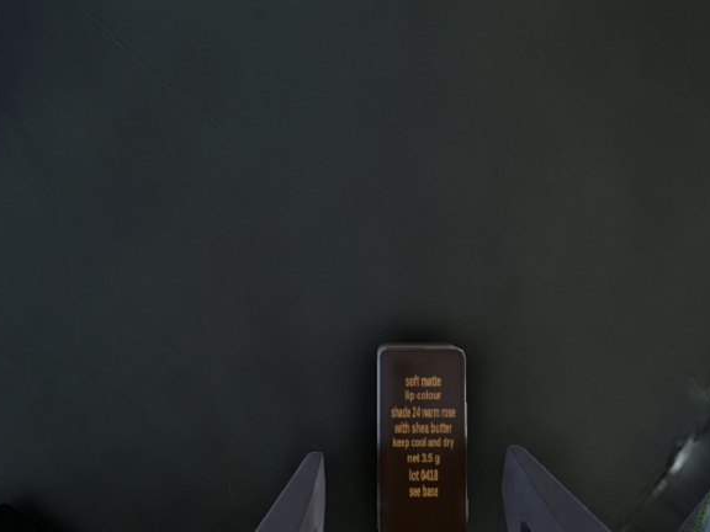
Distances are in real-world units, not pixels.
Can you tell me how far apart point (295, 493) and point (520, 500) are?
0.045 m

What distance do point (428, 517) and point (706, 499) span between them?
0.069m

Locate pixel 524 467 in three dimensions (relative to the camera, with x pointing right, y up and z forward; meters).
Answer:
(0.034, -0.041, 0.099)

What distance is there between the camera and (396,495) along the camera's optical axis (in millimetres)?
107

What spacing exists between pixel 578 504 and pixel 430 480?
31 mm

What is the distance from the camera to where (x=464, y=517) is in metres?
0.106

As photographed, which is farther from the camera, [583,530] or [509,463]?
[509,463]

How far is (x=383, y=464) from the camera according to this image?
10.8cm

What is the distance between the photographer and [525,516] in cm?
9.6

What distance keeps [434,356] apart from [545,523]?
37 millimetres

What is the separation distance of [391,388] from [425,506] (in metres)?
0.026

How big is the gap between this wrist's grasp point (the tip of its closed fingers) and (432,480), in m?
0.009

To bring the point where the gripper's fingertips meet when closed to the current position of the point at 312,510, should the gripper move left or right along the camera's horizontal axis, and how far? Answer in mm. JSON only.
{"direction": "left", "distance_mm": 22}

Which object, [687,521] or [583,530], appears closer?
[583,530]

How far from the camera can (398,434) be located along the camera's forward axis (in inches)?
4.24

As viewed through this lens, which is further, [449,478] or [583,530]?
[449,478]

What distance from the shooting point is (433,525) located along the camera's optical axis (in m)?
0.106

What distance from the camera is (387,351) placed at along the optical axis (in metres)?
0.110

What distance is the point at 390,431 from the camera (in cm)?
10.8

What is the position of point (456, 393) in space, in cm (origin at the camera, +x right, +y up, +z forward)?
(2.2, -2.8, 10.8)

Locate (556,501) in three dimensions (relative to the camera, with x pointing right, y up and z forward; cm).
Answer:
(3.5, -4.1, 8.6)

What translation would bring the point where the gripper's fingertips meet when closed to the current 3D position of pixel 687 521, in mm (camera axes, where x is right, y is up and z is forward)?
(66, -14, 1)

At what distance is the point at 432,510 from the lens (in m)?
0.106
